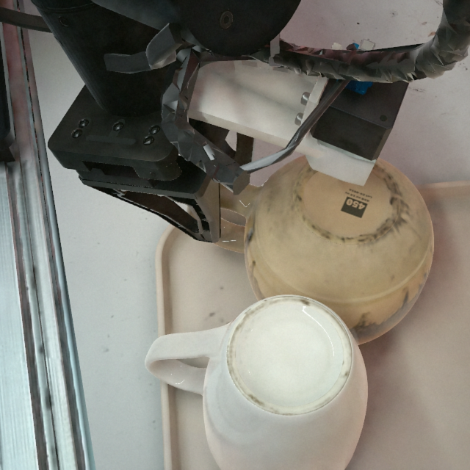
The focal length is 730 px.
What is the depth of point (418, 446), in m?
0.388
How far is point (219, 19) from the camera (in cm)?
21.4
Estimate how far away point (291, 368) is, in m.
0.305
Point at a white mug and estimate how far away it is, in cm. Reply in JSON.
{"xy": [260, 389], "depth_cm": 29.8}
